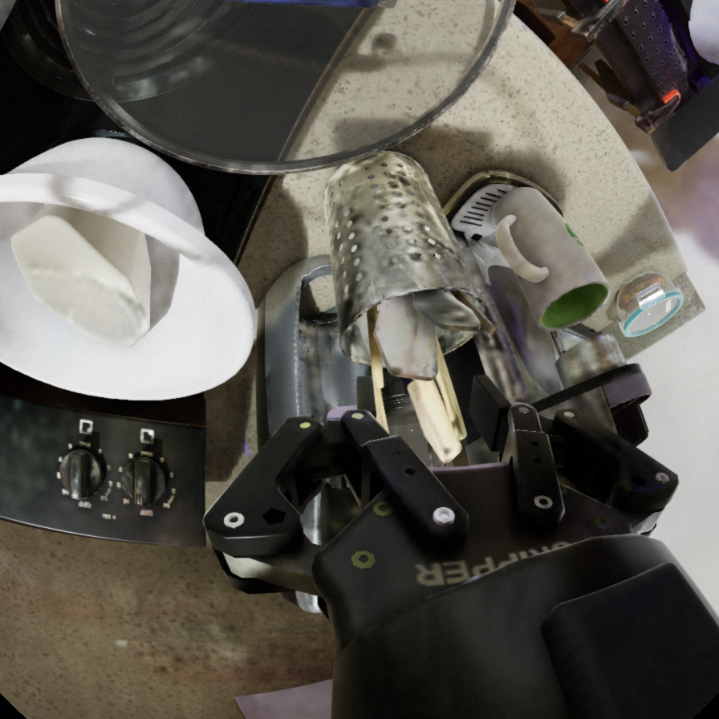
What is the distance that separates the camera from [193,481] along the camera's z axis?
33.8 cm

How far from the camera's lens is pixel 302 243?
0.40 meters

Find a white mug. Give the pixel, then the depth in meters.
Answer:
(523, 234), 0.308 meters

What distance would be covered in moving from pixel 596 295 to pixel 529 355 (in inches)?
3.91

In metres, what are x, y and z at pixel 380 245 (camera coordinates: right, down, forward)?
(0.016, -0.084, 0.245)

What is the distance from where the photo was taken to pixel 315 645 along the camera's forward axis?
1.324 feet

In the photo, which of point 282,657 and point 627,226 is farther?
point 627,226

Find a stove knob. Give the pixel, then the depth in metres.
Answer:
(146, 479), 0.286 metres

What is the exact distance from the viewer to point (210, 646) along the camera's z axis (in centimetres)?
33.4

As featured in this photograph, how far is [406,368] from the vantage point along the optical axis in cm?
19.8

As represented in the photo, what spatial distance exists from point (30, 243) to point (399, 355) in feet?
0.88

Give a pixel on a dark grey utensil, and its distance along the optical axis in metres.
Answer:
(449, 318), 0.192 metres

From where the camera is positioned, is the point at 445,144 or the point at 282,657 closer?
the point at 445,144

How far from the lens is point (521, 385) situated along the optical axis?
29.9 cm

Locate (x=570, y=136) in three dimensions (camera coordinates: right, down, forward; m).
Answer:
(0.240, -0.248, 0.281)

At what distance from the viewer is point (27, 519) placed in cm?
22.2

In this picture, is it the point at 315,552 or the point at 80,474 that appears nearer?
the point at 315,552

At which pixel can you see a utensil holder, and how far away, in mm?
(350,242), 267 mm

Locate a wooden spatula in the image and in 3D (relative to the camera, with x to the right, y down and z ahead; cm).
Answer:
[438, 418], at (7.3, 5.5, 31.2)

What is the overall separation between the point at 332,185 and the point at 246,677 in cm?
64.4

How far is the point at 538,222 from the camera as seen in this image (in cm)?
29.8

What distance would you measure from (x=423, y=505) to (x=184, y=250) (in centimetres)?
14.8
